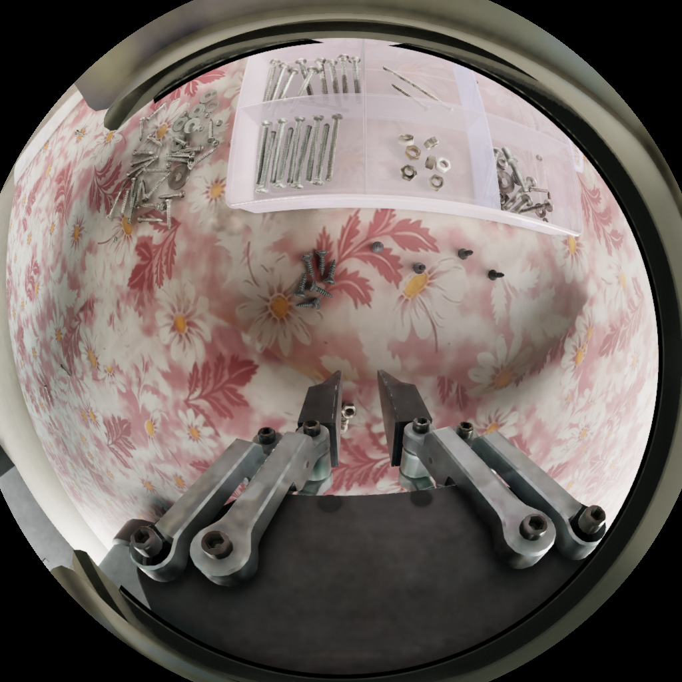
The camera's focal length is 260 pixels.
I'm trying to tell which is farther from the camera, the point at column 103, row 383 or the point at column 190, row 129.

The point at column 103, row 383.

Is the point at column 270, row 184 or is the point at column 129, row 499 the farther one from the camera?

The point at column 129, row 499.

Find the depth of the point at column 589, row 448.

About 19.6 cm.

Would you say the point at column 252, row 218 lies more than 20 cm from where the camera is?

Nope.

